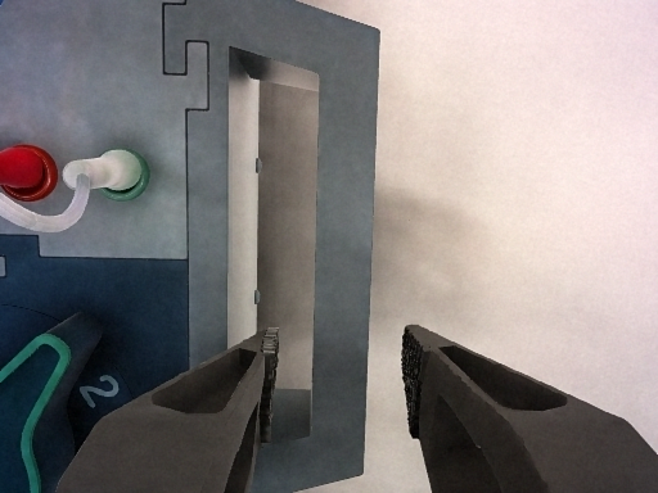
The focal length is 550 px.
Guess how far the white plug located at <111, 173> is from the lens. Answer in millimeters. Return JSON.
Answer: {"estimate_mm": 116}
Guess how far the patch cable located at <73, 211> is from the lens. Answer in millimeters. Return JSON.
Answer: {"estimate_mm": 88}
Guess how far the red plug located at <23, 166> is from the lens. Answer in millimeters. Return JSON.
Answer: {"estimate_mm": 127}
Guess how far the surface at <334, 69> is from the lens. Answer in millimeters. Return JSON.
Answer: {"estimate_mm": 136}
Guess how far the surface at <5, 5> is from the lens. Answer in millimeters. Return JSON.
Answer: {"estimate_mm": 132}
